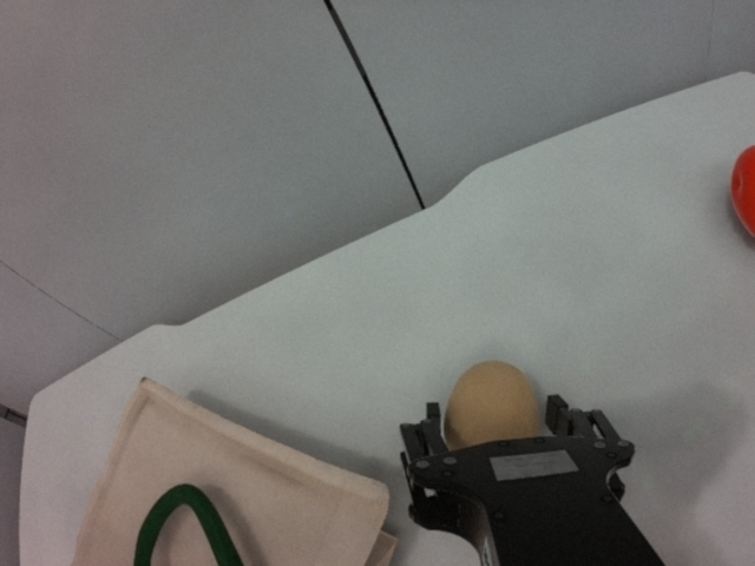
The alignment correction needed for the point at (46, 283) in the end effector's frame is 43.5 centimetres left and 5.9 centimetres up.
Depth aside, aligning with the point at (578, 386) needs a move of 5.9 centimetres right and 0.6 centimetres up.
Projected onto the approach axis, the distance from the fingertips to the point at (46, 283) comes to 8.5 centimetres.
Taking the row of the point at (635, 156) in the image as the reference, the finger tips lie below it.
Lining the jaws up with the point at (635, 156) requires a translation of 15.7 centimetres right and 17.5 centimetres up.
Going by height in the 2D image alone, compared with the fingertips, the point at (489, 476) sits lower.
